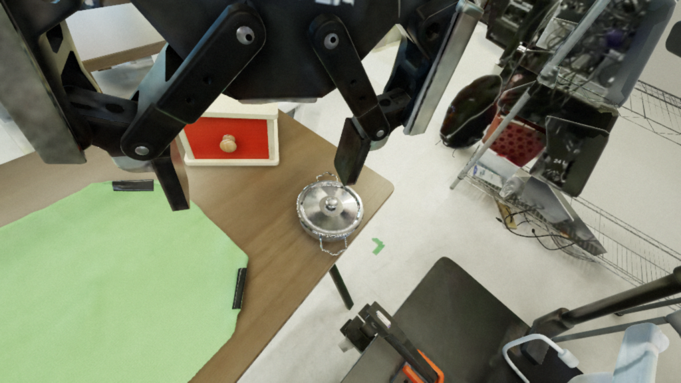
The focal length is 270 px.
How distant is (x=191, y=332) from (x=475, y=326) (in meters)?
0.343

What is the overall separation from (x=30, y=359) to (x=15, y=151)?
1470 mm

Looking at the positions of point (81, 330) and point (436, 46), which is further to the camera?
point (81, 330)

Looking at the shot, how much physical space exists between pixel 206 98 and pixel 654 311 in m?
2.051

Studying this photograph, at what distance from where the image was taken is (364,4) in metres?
0.085

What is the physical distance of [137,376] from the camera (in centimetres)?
26.2

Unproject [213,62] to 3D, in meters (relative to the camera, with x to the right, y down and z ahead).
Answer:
(-0.037, -0.037, 0.077)

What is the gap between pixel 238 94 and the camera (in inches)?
3.69

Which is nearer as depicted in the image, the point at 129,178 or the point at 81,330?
the point at 81,330

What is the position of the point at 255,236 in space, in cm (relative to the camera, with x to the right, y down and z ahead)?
(-12.0, 6.3, 37.5)

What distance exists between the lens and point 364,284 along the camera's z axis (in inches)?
43.06

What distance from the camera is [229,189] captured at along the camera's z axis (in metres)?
0.414

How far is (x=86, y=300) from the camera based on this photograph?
292 mm

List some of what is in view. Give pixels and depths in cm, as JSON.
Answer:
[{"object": "silver pot", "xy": [334, 239], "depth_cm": 37.9}, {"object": "silver lid", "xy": [337, 219], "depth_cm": 37.8}]

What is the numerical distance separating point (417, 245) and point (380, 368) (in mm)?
1010

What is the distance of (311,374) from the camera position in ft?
2.883

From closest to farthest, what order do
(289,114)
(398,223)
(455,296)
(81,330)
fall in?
(81,330) < (455,296) < (289,114) < (398,223)

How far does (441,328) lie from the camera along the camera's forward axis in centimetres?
33.5
